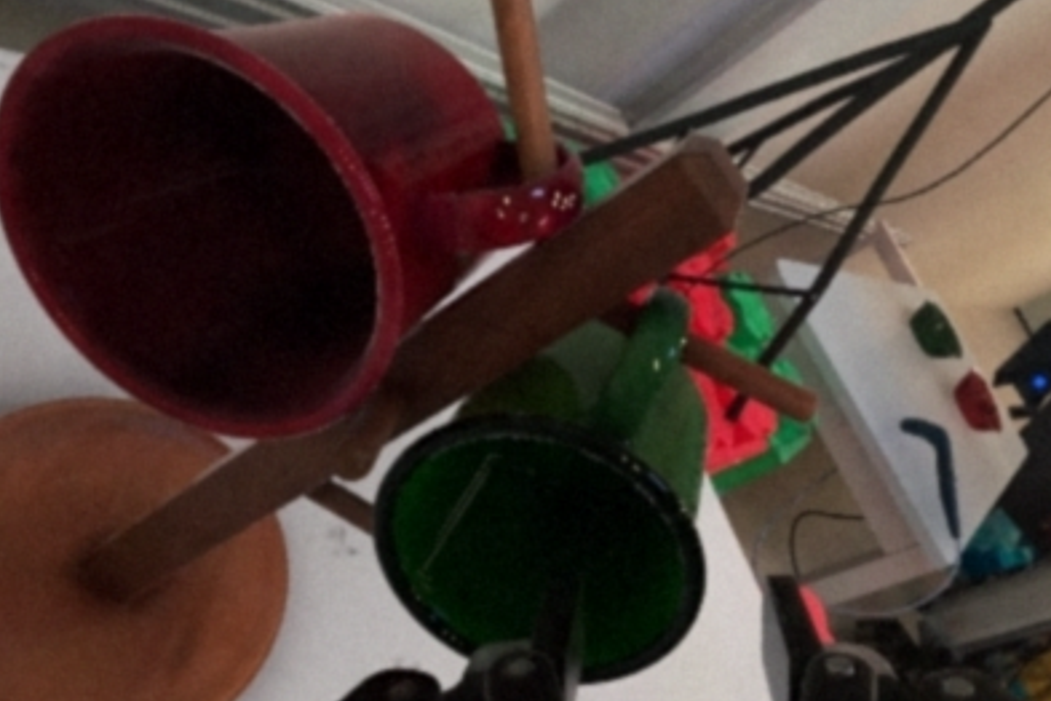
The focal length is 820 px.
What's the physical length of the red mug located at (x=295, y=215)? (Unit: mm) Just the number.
120

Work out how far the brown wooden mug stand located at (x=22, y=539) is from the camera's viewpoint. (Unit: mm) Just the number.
305

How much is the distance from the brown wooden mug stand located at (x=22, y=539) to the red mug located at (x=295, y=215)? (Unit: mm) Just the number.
165

